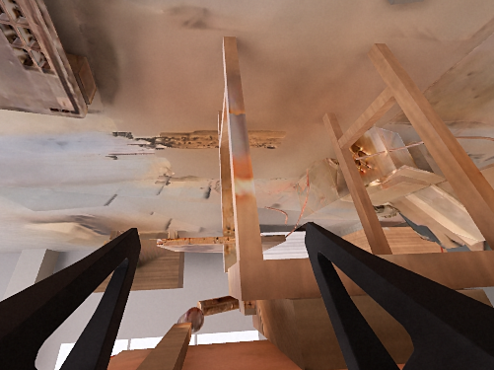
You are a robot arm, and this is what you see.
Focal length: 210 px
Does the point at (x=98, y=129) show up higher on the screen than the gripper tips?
yes
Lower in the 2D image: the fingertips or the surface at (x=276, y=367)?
the surface at (x=276, y=367)
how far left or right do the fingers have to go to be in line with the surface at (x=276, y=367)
right: 7.4 cm
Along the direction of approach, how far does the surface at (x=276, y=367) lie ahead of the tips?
6.1 cm
